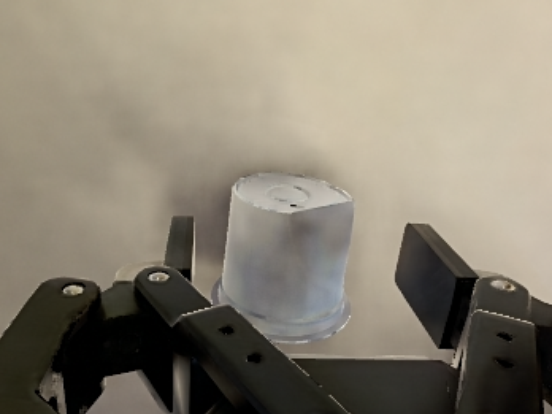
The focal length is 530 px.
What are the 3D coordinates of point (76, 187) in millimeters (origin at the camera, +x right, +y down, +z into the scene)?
(-73, -7, 188)

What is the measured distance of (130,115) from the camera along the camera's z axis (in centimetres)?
17.5

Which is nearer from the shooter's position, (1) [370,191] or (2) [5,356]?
(2) [5,356]

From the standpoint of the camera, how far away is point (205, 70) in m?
0.170

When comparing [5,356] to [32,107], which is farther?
[32,107]

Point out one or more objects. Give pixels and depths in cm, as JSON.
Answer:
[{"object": "white coffee pod", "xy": [279, 289], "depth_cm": 16.9}]

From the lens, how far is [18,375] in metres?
0.083

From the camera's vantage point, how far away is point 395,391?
93 mm

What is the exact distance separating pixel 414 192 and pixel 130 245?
11.1 centimetres

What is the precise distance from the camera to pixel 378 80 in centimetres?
17.9

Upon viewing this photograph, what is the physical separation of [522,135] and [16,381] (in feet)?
0.593

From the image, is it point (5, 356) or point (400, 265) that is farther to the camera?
point (400, 265)

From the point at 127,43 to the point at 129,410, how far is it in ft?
0.620

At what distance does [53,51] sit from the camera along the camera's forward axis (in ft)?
0.527

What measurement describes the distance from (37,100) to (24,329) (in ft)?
0.325

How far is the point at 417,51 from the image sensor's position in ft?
0.577

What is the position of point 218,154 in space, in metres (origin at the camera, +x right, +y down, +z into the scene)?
(-0.021, -0.018, 0.187)

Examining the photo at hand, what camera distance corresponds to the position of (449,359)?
26.4cm
